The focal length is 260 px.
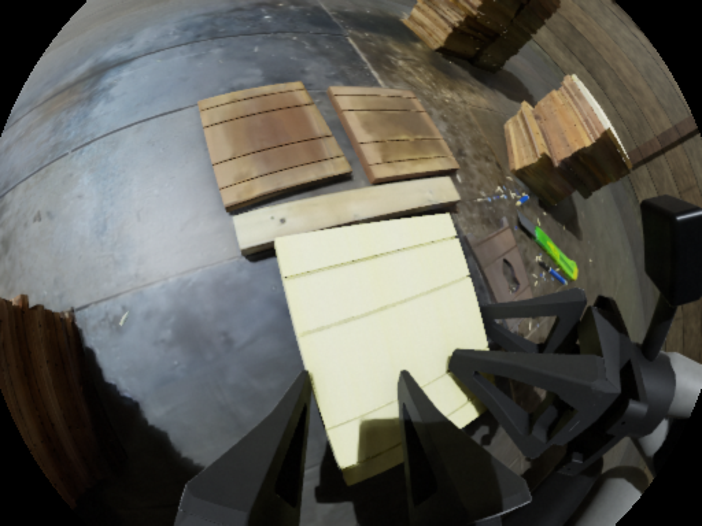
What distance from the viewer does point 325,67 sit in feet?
0.893

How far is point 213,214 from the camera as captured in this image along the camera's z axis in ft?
0.610

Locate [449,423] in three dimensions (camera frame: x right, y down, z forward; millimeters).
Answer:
(32, 52, 67)

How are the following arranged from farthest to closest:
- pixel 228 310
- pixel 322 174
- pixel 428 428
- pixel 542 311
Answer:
pixel 322 174, pixel 228 310, pixel 542 311, pixel 428 428

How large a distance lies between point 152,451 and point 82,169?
0.273 m

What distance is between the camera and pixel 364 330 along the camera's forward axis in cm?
12.5

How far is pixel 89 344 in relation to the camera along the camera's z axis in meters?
0.123

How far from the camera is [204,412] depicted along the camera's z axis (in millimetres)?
147

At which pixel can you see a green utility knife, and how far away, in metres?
(554,255), 0.319 metres

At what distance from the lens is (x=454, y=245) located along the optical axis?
15.7cm

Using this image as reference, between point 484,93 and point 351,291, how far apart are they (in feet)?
1.780

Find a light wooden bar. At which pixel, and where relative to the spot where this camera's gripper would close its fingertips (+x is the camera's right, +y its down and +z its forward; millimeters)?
[402, 202], offset (45, -110, 116)

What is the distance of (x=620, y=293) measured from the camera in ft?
1.576

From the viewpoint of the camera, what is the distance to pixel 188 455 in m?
0.131

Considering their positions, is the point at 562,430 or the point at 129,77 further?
the point at 129,77

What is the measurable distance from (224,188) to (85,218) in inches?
5.78

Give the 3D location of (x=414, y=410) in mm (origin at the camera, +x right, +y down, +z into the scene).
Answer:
(23, 53, 80)

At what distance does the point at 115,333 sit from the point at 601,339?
0.313 m

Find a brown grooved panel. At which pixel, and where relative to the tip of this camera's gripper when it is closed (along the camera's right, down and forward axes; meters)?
(399, 147), offset (0.051, -0.178, 0.142)

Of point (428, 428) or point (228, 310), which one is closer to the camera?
point (428, 428)
